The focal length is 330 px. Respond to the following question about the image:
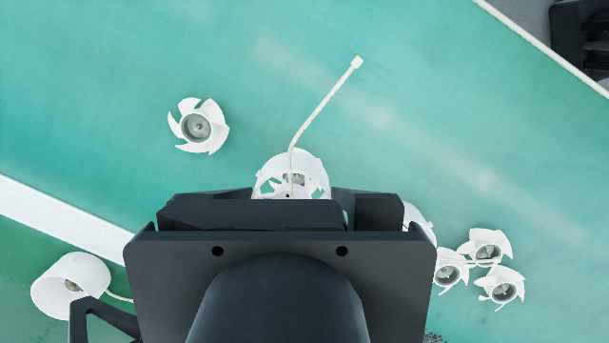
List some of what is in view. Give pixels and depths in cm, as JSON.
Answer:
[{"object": "white fan blade", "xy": [208, 136], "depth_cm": 24.5}, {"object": "white fan housing", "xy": [306, 164], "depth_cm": 20.2}]

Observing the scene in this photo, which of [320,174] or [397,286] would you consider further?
[320,174]

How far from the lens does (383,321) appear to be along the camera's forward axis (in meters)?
0.12

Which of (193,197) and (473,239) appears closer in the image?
(193,197)

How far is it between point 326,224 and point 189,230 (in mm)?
50

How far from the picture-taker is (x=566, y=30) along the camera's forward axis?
2.053ft

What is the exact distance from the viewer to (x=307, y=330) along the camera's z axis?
0.256ft

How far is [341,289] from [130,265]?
0.07 metres

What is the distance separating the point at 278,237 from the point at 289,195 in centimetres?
9.1

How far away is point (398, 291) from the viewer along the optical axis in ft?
0.36

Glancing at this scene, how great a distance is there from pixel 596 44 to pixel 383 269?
0.72m

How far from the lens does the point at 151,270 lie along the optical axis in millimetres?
108

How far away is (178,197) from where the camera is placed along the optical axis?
13.0cm

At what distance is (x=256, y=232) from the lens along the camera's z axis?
10.8 cm

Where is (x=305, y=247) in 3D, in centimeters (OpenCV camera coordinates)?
(0.0, 2.4, 10.5)

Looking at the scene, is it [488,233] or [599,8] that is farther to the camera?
[599,8]

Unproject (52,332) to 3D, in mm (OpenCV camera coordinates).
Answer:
(-266, 170, 345)

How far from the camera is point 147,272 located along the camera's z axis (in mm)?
108
